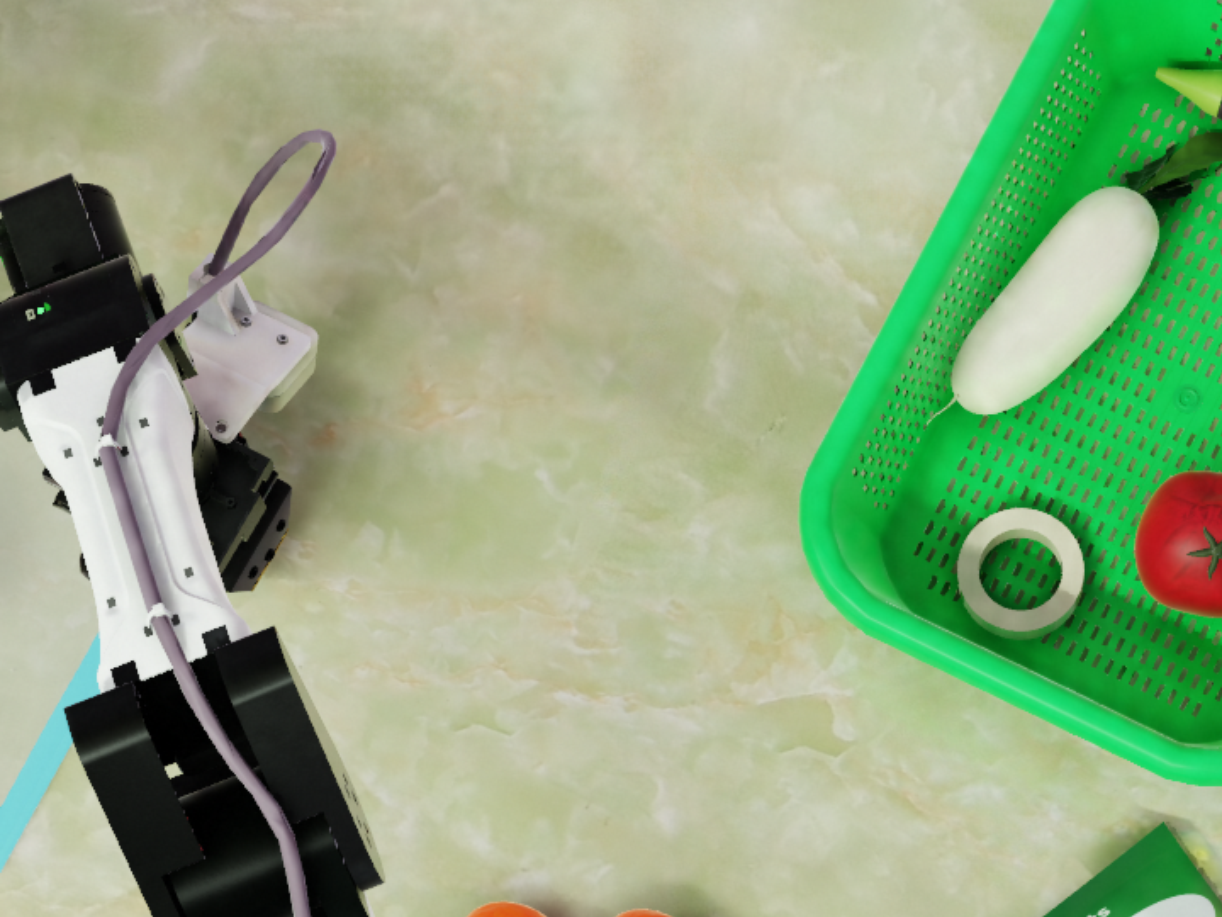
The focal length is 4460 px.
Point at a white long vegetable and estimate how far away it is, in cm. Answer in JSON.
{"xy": [1017, 345], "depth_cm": 211.3}
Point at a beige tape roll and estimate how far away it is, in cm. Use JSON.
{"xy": [1056, 617], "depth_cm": 210.9}
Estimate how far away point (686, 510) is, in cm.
215.3
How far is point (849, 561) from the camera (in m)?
2.052
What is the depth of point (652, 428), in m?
2.164
